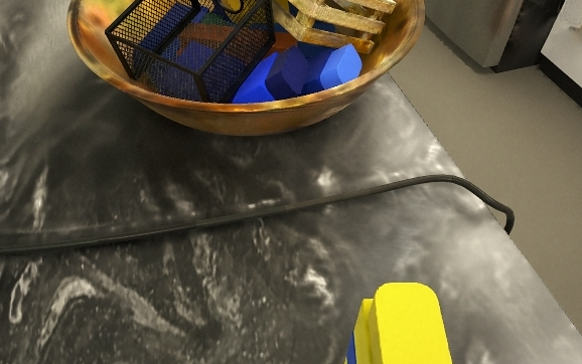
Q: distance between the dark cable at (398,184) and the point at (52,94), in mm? 386 mm
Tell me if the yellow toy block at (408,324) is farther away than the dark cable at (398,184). No
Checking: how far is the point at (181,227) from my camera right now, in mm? 372 mm
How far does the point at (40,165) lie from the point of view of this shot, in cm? 43.0 cm
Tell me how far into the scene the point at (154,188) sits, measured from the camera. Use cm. 40.9 cm
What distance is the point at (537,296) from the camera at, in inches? 13.1 in
